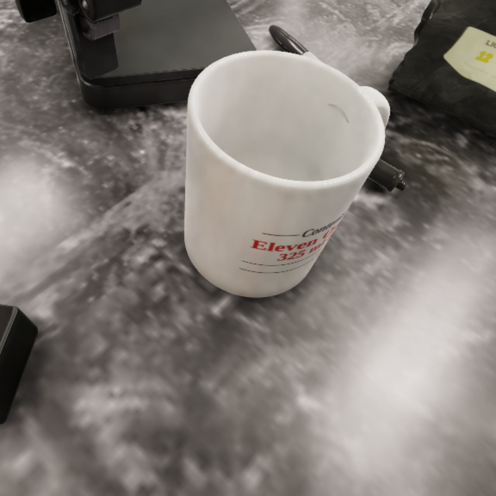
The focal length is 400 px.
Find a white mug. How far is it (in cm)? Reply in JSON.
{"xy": [267, 137], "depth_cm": 22.3}
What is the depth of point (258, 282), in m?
0.204
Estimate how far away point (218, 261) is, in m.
0.199
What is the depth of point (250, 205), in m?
0.154
